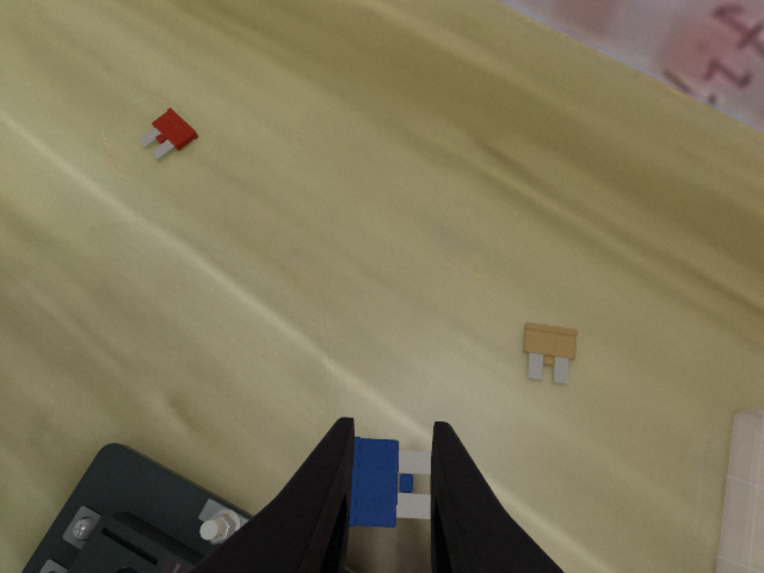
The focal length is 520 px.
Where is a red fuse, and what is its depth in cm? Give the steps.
Position in the image: (182, 135)
Endpoints: (151, 153), (184, 120)
Apparent size = sqrt((184 - 151)^2 + (153 - 120)^2) = 47 px
Physical size: about 2.0 cm
Depth = focal length * physical size / apparent size = 520 * 2.0 / 47 = 22.1 cm
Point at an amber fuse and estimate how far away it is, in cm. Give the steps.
Position in the image: (547, 344)
Endpoints: (523, 349), (575, 357)
Apparent size = sqrt((575 - 523)^2 + (357 - 349)^2) = 53 px
Physical size: about 1.8 cm
Depth = focal length * physical size / apparent size = 520 * 1.8 / 53 = 17.7 cm
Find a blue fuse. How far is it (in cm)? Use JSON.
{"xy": [373, 454], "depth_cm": 11.1}
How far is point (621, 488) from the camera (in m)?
0.166
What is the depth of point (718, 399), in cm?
17.5
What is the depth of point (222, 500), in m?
0.163
